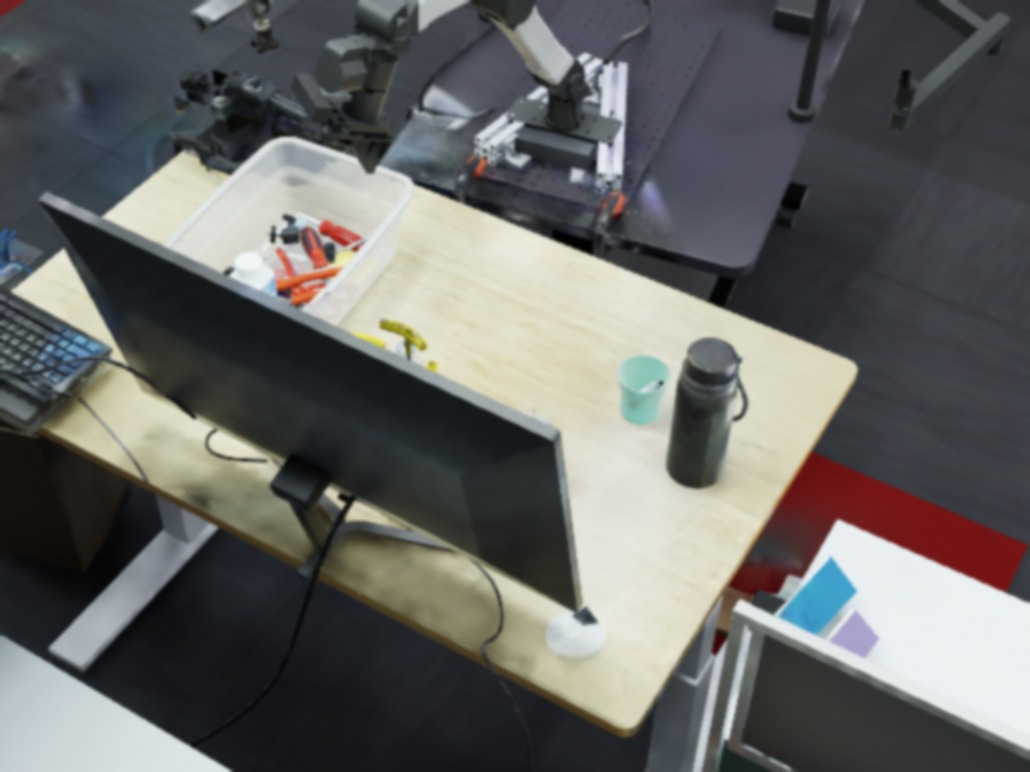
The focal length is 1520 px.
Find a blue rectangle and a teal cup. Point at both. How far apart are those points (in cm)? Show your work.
Blue rectangle: pixel (823, 583), depth: about 213.4 cm
Teal cup: pixel (638, 370), depth: about 224.5 cm
Difference across the image: about 38.9 cm
Depth difference = 224.5 - 213.4 = 11.1 cm
Straight-line distance = sqrt(difference across the image^2 + depth difference^2) = sqrt(38.9^2 + 11.1^2) = 40.5 cm
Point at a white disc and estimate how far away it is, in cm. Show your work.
Pixel: (583, 642)
Edge pixels: (549, 649), (600, 624)
Size in pixels = sqrt((600 - 549)^2 + (649 - 624)^2) = 57 px
True size: about 7.8 cm
Distance from the camera = focal length * true size / size in pixels = 1520 * 7.8 / 57 = 208.0 cm
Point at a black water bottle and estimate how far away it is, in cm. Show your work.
Pixel: (689, 433)
Edge pixels: (673, 415), (732, 423)
Size in pixels = sqrt((732 - 673)^2 + (423 - 415)^2) = 60 px
True size: about 8.1 cm
Distance from the camera = focal length * true size / size in pixels = 1520 * 8.1 / 60 = 205.2 cm
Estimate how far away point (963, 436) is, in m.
3.298
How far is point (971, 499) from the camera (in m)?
3.178
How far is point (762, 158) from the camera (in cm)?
271.4
